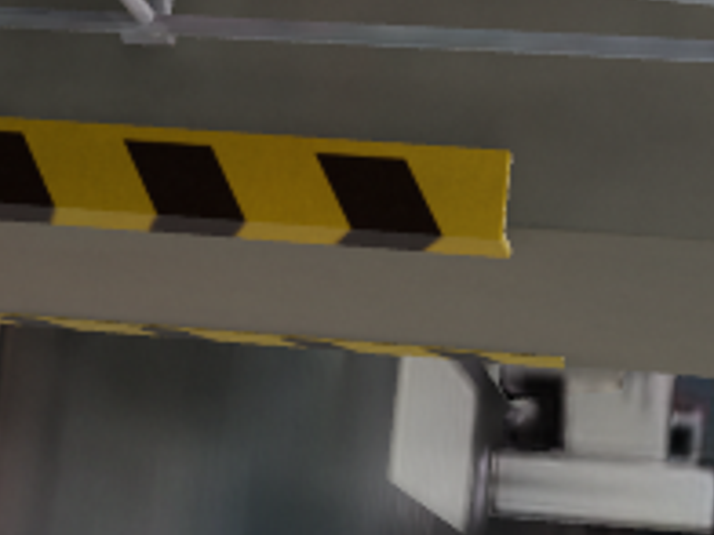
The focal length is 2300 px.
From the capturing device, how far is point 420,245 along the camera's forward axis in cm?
216.9

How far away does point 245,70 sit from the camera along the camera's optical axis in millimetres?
2189

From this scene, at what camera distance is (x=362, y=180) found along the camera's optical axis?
84.03 inches

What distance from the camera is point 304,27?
206.5 centimetres

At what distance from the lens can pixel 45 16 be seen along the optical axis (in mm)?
2134

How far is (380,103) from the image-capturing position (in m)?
2.161

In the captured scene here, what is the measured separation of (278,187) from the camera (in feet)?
7.041

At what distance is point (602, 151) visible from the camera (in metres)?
2.118

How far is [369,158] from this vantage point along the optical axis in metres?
2.137

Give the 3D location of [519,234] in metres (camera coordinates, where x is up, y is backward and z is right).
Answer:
(0.031, -2.145, 0.152)
